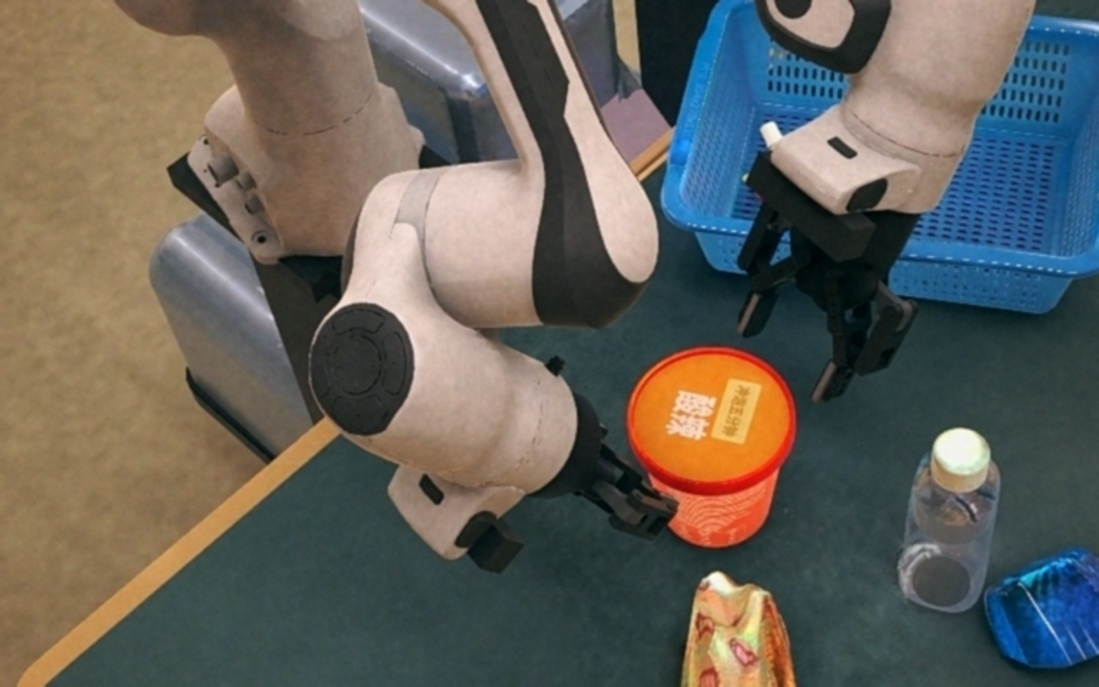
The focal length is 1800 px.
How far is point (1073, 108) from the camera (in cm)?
151.6
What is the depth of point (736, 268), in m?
1.478
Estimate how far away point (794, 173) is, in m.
1.155
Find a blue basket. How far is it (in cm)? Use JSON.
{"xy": [1079, 201], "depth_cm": 144.4}
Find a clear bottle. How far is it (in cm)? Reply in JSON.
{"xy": [940, 514], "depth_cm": 118.5}
